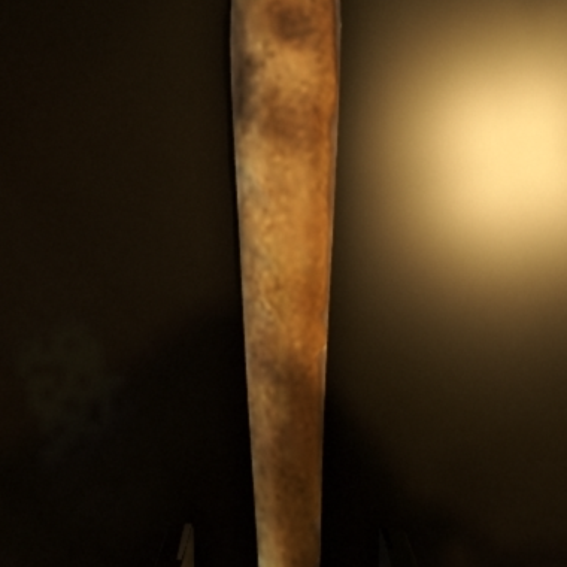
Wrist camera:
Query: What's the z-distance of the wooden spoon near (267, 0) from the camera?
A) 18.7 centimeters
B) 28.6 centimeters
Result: A
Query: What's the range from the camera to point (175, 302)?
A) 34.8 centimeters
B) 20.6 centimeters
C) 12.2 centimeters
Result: B
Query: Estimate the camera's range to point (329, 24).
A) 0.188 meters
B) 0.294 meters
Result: A
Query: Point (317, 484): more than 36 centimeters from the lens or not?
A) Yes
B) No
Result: B
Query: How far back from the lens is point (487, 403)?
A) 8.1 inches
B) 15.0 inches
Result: A
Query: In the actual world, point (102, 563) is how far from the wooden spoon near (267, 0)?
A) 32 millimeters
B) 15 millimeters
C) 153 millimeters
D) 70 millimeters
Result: C
